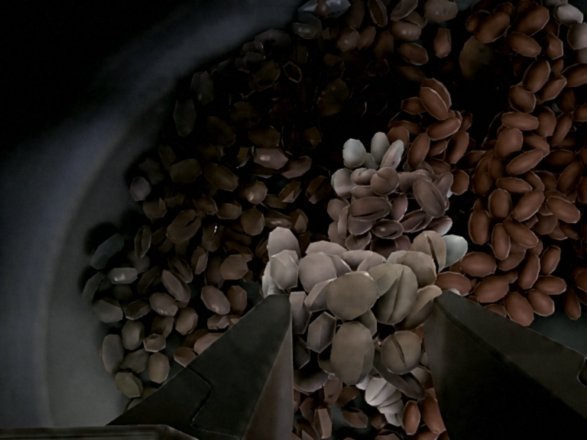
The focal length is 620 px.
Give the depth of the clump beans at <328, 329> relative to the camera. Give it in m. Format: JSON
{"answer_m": 0.098}

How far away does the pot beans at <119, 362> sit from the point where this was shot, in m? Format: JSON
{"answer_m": 0.179}

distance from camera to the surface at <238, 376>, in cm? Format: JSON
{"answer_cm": 7.3}

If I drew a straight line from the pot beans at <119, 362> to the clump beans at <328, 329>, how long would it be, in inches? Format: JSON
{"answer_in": 4.0}

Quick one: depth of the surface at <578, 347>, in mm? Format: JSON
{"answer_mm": 183}

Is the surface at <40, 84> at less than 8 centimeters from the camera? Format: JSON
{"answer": false}

